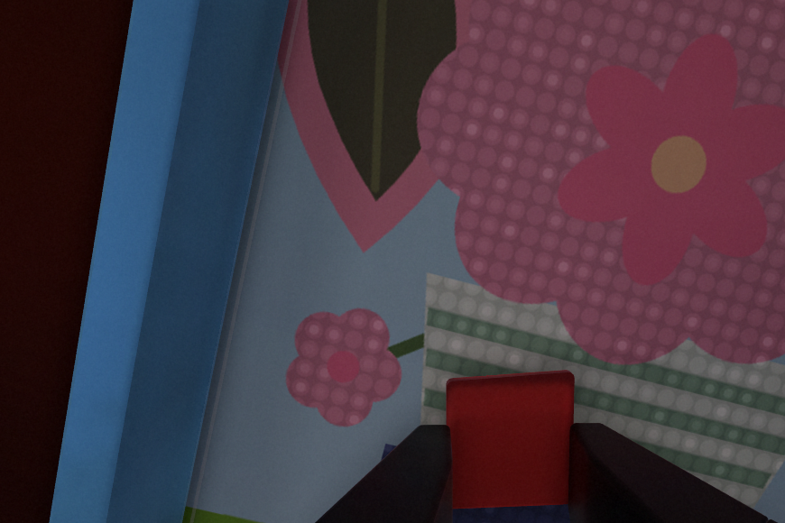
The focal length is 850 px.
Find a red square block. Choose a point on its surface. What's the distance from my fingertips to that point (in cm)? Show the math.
Where the fingertips would meet: pixel (504, 462), depth ≈ 11.2 cm
Red square block: pixel (524, 451), depth ≈ 10.9 cm
Ahead = object depth - fingertip depth = 10.9 - 11.2 = -0.3 cm
Right of the fingertips ≈ 0.2 cm
Down from the fingertips ≈ -0.2 cm
Total distance = √(ahead² + right² + down²) = √((-0.3)² + 0.2² + (-0.2)²) = 0.4 cm
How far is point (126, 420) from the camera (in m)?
0.10
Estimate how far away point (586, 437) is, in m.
0.10
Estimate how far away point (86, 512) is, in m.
0.11
